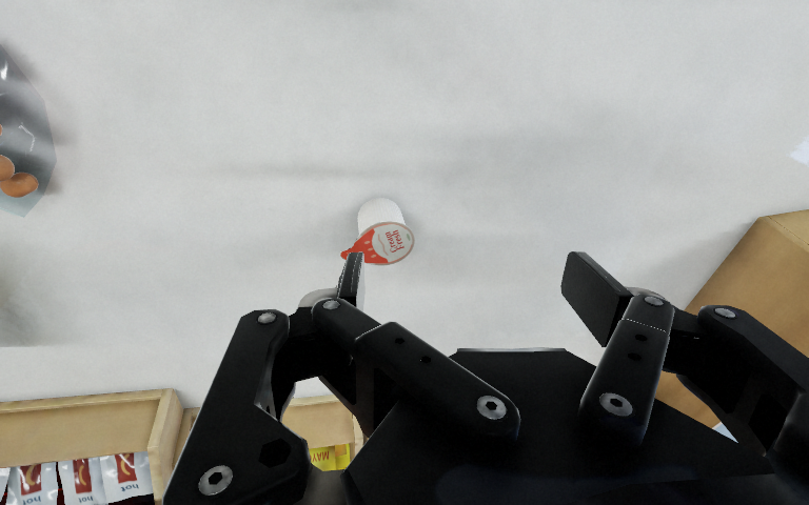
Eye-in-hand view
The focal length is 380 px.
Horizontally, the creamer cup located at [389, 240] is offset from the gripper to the left.
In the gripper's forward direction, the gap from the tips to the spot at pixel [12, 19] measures 2 centimetres.
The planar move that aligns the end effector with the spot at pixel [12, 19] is 18 centimetres left and 10 centimetres up.
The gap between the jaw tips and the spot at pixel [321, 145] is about 10 centimetres.
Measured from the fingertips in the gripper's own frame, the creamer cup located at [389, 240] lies 3 centimetres left, 1 centimetre down and 5 centimetres forward.
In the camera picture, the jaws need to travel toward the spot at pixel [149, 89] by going up.
